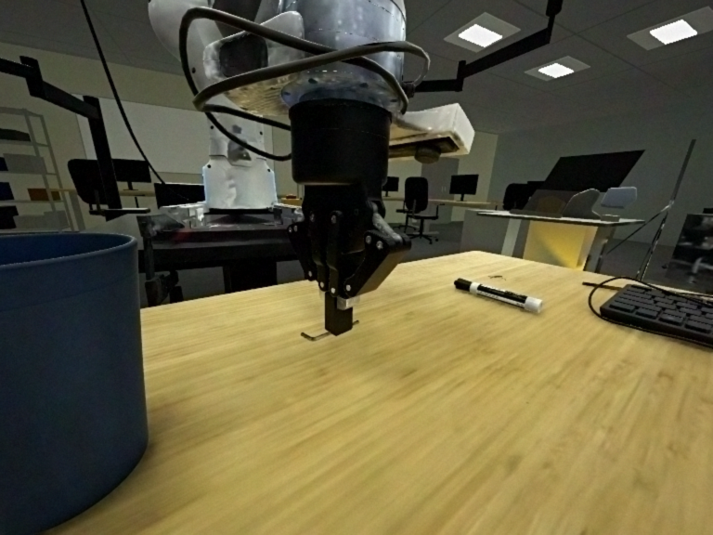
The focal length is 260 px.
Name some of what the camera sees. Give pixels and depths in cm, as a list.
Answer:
- black marker (495, 293): 38.1 cm

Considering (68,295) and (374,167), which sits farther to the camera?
(374,167)

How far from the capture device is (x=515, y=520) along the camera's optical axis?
0.12 m

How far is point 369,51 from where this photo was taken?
0.433ft

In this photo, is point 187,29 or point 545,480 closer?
point 545,480

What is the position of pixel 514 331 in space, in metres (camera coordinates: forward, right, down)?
(0.300, 0.181, 0.073)

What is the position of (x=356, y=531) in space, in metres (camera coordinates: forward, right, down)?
(0.117, 0.000, 0.118)

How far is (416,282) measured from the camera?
0.46 meters

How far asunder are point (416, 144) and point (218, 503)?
0.27m

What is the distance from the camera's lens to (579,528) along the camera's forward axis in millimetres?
121

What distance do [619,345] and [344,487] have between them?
31.8cm

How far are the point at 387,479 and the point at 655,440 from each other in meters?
0.17

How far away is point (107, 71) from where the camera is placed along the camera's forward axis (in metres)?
0.53

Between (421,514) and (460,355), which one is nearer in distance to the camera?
(421,514)

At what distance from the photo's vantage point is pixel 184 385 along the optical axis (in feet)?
0.66

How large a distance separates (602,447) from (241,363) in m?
0.26

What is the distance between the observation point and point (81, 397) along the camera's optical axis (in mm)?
109

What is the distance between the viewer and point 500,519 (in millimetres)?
123
